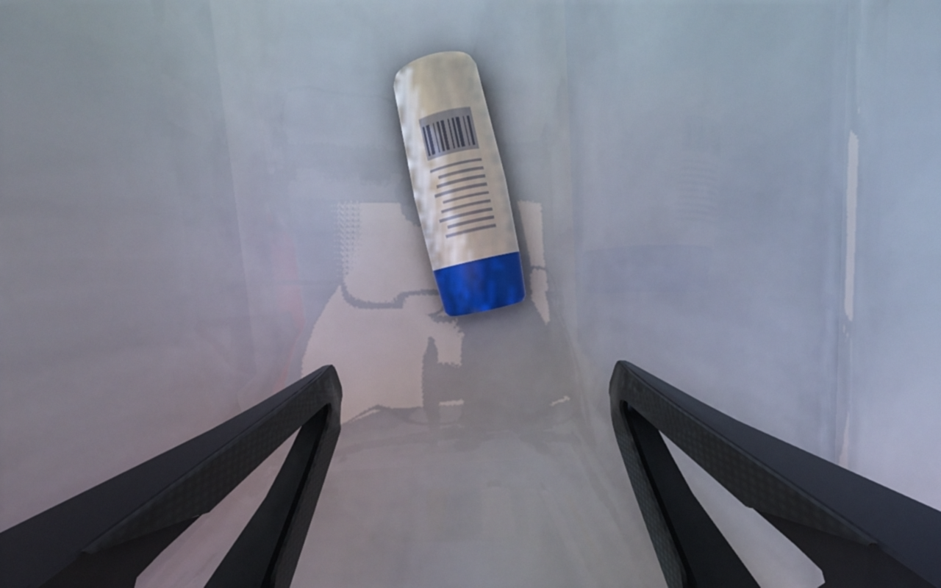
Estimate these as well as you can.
Please give the three-axis offset from the jaws to the point at (212, 39). In meters, please. No need to be exact. Reply in plain English.
0.15 meters to the left, 0.12 meters up and 0.15 meters forward, gripper frame.

How far do the fingertips need to slide left or right to match up with the point at (635, 227) (meters)? No need to be exact. Reply in plain English.
My estimate is 0.08 meters to the right.

In a straight line, how far is the white bottle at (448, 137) from the fingertips (meters)? No need to be exact. Reply in plain English.
The white bottle is 0.14 meters away.

Where does the point at (635, 323) sit, left or right, with respect to the gripper? Reply in plain English.
Right, that's it.

fingertips to the point at (635, 227), forward component along the gripper's axis only (meters)? No need to be exact. Reply in plain English.
I'd say 0.08 meters.

Along the direction of approach, how far does the point at (635, 323) lie ahead of the tips (meters)? No need to be exact. Reply in plain English.
0.05 meters ahead.

up/down in my cam frame to face the point at (635, 227)
Reply in plain English.
Go up.

